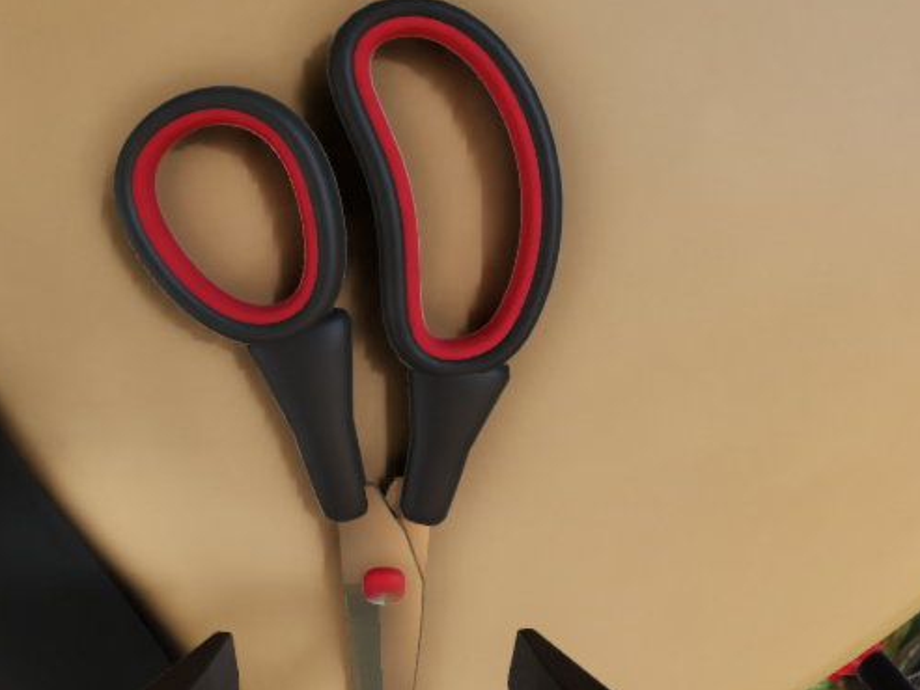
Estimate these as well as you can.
Which one's closer to my fingers, the scissors at (474, 375) or the spot at pixel (150, 265)? The scissors at (474, 375).
Tell me the distance from the camera to the spot at pixel (689, 207). Say it as you would aloud. One hundred twelve millimetres.
how far from the spot at pixel (749, 310) are the gripper tips right now
Say it as you would aloud. One hundred eleven millimetres.
Horizontal alignment with the spot at pixel (689, 207) requires moving which way, left or right? Right.
